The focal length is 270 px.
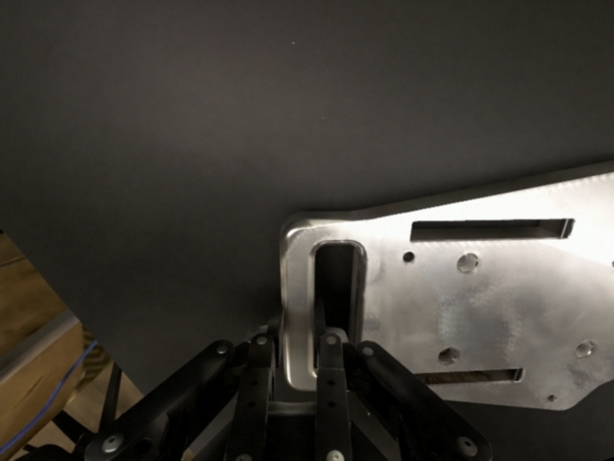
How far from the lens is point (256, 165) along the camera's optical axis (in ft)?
0.556

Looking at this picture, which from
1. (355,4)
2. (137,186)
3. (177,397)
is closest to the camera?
(177,397)

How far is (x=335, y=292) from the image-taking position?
20.0 centimetres

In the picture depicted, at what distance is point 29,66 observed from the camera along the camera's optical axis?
0.493 feet

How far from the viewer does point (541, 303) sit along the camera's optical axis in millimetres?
176

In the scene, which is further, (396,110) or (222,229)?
(222,229)

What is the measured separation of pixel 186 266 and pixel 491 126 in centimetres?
21.8

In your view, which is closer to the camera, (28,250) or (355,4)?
(355,4)

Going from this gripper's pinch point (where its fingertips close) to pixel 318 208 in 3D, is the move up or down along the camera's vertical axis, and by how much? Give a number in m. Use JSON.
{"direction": "up", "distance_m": 0.068}

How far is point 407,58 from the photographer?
152 mm

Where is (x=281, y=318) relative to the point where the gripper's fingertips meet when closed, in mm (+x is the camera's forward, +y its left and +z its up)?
(-23, 9, 3)

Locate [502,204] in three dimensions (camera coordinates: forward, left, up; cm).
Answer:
(15.2, -11.0, 1.5)

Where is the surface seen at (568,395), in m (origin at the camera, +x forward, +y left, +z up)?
(0.206, -0.199, -0.126)

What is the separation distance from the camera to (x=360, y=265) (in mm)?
161

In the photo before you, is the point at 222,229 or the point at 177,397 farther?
the point at 222,229

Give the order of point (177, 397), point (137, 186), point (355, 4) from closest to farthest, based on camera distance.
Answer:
point (177, 397) < point (355, 4) < point (137, 186)

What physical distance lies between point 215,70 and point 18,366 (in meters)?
0.742

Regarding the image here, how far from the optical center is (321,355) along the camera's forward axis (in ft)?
0.408

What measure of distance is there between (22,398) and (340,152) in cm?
108.5

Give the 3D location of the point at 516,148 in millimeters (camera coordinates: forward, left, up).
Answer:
(169, -131, 51)

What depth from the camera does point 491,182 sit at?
17.6 cm

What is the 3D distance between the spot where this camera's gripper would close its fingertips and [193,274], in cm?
8.0

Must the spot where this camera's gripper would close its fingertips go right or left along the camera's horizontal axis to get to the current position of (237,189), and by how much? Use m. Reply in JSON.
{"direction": "left", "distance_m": 0.039}

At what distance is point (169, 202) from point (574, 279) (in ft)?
0.867

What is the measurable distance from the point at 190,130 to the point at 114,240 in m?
0.093

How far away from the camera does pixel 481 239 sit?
15.9 centimetres

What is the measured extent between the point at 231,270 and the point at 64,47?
15.7 cm
